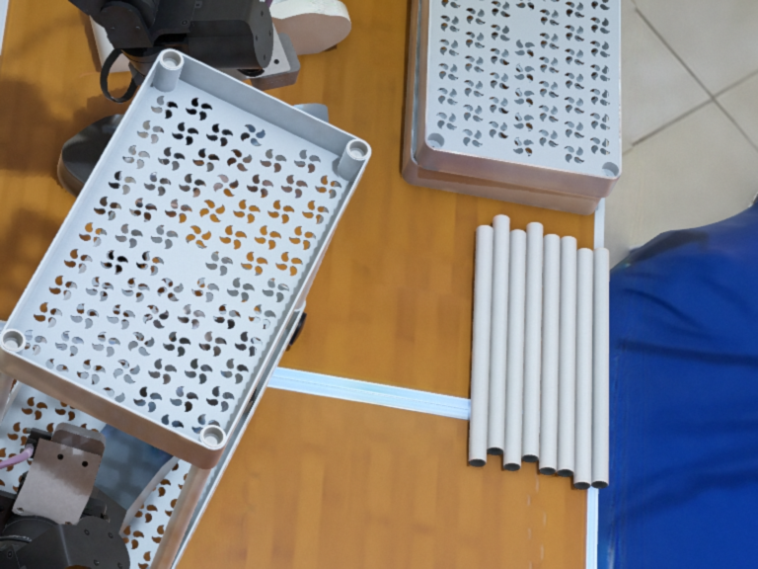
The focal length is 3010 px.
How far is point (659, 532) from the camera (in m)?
3.214
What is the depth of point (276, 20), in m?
2.829
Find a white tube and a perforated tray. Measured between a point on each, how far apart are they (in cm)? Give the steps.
White tube: pixel (530, 452), depth ≈ 271.6 cm
Perforated tray: pixel (568, 177), depth ≈ 282.5 cm
Difference in the image plane ≈ 25.6 cm
Depth difference = 282.5 − 271.6 = 10.9 cm
Straight-line distance = √(difference in the image plane² + depth difference²) = √(25.6² + 10.9²) = 27.8 cm
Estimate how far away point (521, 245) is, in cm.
282.9
